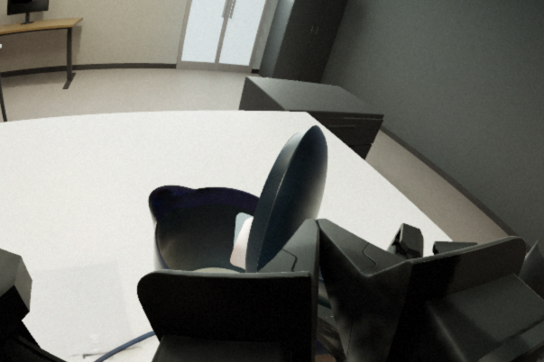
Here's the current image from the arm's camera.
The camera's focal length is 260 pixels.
hand lateral shift for the point at 167,239: 13.1 cm to the left
hand lateral shift for the point at 207,246: 11.1 cm to the left
hand lateral shift for the point at 189,230: 11.7 cm to the left
